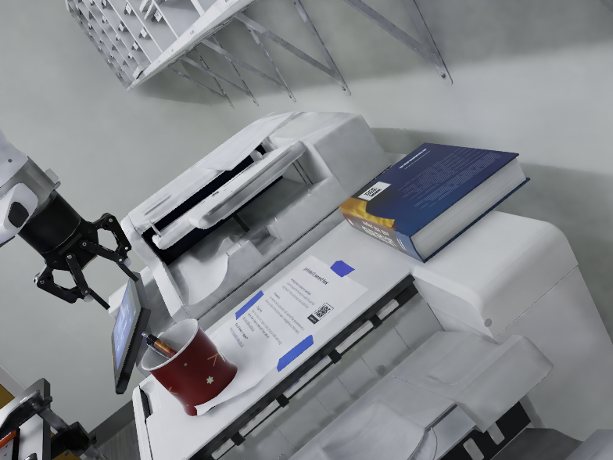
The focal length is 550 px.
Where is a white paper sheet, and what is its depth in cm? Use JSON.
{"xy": [285, 310], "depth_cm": 83.0}
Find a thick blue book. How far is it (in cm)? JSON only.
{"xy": [423, 190], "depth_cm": 78.7}
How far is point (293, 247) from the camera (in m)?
0.978
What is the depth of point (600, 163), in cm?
78.9
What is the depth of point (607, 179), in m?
0.798
